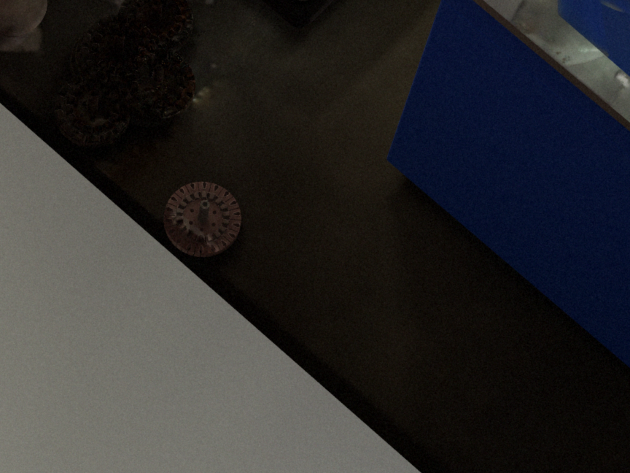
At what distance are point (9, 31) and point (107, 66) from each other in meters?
0.181

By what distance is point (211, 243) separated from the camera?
4272mm

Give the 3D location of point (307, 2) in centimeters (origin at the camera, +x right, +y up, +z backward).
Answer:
(-1.3, 40.0, -436.2)

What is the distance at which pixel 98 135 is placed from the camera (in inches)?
169.66

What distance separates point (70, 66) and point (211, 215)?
14.82 inches

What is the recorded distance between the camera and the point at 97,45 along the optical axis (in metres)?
4.329

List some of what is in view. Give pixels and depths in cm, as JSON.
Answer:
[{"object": "stator", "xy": [86, 112], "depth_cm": 432.1}]

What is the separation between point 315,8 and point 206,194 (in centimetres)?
37.7

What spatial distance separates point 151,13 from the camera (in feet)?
14.380

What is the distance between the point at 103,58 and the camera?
4.330 meters

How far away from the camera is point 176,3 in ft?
14.477

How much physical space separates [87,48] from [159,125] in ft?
0.604

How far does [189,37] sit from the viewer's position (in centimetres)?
440.4

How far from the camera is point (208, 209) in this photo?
13.885 ft

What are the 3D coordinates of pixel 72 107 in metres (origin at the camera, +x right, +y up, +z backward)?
(-0.411, 0.218, -4.314)
